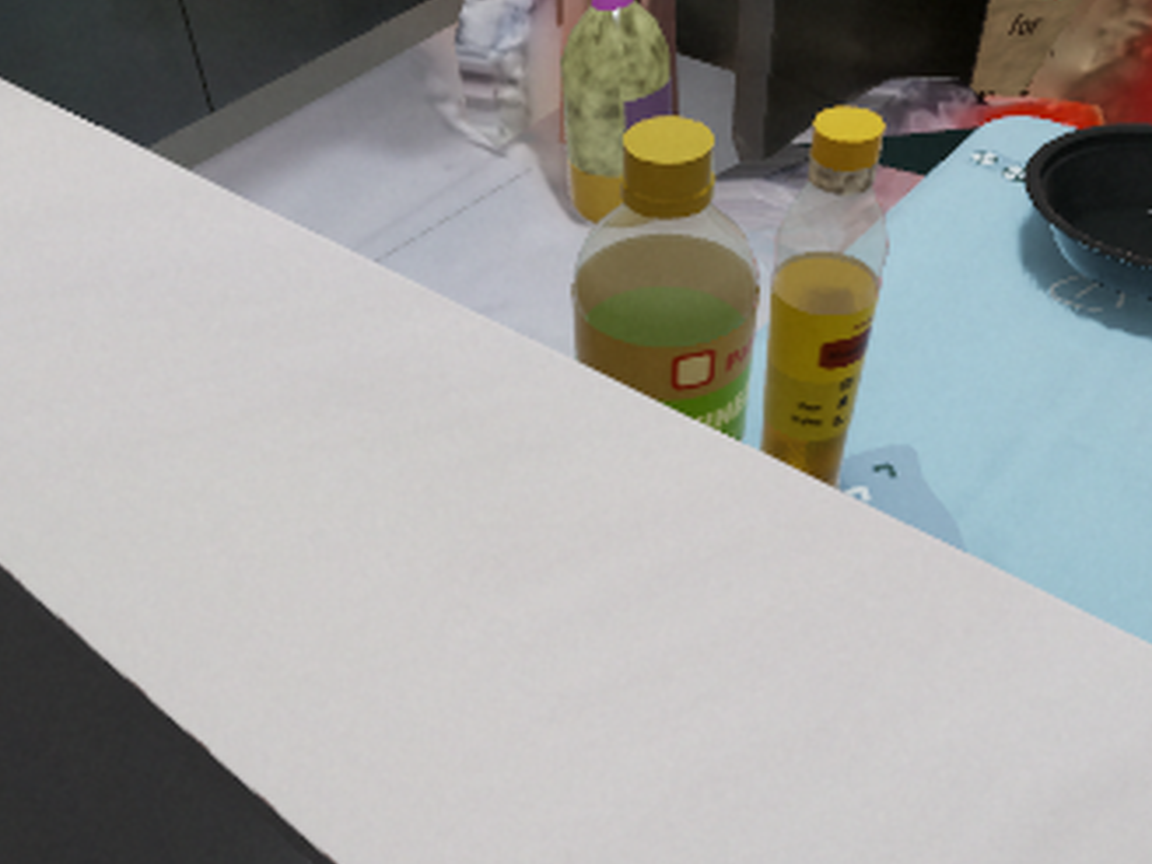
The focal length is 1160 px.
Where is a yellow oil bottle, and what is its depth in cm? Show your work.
Pixel: (838, 229)
Opposite edges: (770, 283), (878, 304)
Apparent size = √((878 − 770)² + (304 − 283)²) = 110 px
Physical size ≈ 4.7 cm
Depth = focal length × physical size ÷ apparent size = 1160 × 4.7 ÷ 110 = 49.6 cm
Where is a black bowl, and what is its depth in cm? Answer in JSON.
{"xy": [1132, 215], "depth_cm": 74.1}
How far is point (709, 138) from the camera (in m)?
0.370
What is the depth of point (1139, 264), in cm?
63.5
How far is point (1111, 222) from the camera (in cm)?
73.7
